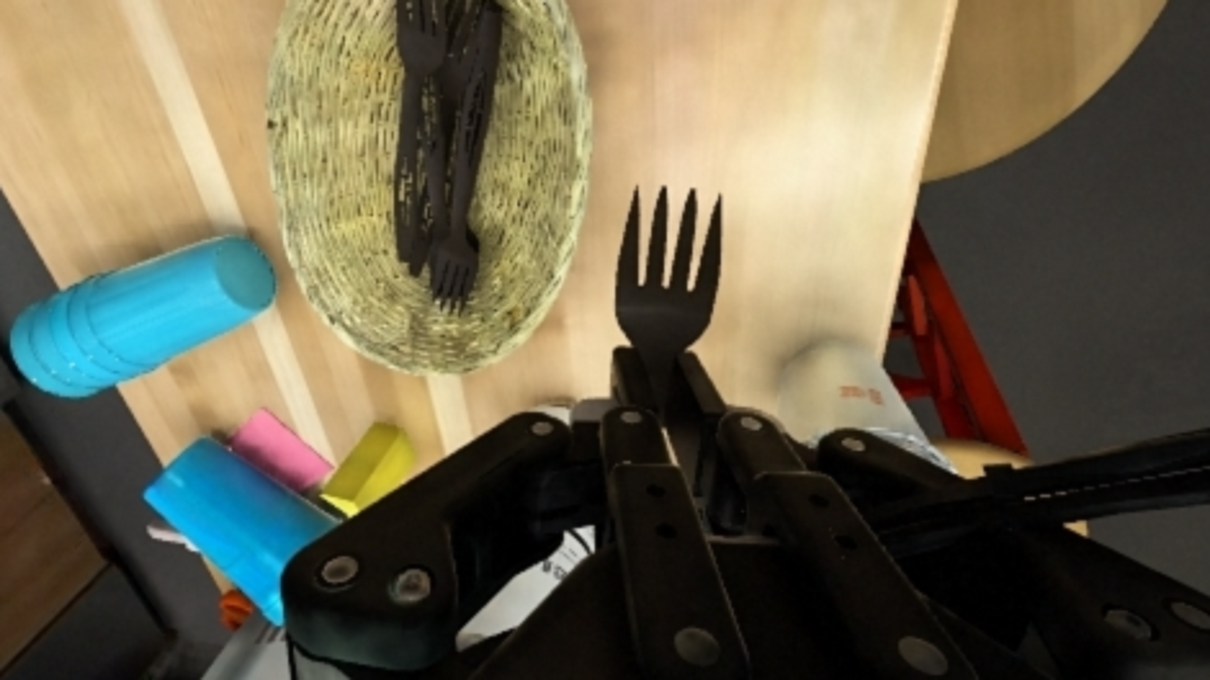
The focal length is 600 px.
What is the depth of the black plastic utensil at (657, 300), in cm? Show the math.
Real span: about 2.5 cm
Endpoints: (615, 292), (712, 312)
Span in pixels = sqrt((712 - 615)^2 + (312 - 292)^2) = 99 px
Distance from the camera = focal length * real span / span in pixels = 600 * 2.5 / 99 = 15.2 cm
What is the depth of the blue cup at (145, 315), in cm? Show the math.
Real span: about 13.2 cm
Endpoints: (72, 338), (275, 276)
Span in pixels = sqrt((275 - 72)^2 + (338 - 276)^2) = 212 px
Distance from the camera = focal length * real span / span in pixels = 600 * 13.2 / 212 = 37.4 cm
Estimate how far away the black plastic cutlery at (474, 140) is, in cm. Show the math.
Real span: about 16.6 cm
Endpoints: (450, 316), (493, 10)
Span in pixels = sqrt((493 - 450)^2 + (316 - 10)^2) = 309 px
Distance from the camera = focal length * real span / span in pixels = 600 * 16.6 / 309 = 32.2 cm
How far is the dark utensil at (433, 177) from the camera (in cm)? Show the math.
Real span: about 9.9 cm
Endpoints: (428, 75), (437, 249)
Span in pixels = sqrt((437 - 428)^2 + (249 - 75)^2) = 174 px
Distance from the camera = focal length * real span / span in pixels = 600 * 9.9 / 174 = 34.1 cm
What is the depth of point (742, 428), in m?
0.121
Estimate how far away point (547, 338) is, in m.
0.386
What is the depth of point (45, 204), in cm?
43.6
